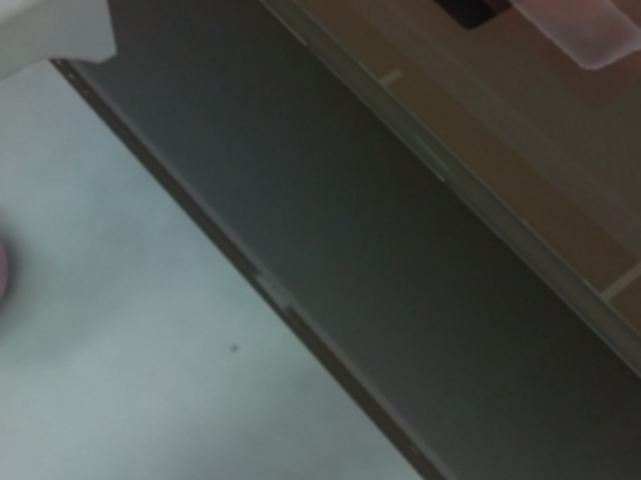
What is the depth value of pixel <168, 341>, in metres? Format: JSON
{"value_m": 0.351}
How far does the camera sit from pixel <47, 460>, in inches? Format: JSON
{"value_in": 12.6}
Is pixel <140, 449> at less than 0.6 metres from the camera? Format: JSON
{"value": true}
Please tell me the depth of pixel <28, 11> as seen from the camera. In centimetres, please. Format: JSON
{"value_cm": 10.7}
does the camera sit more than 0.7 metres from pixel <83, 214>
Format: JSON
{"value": false}
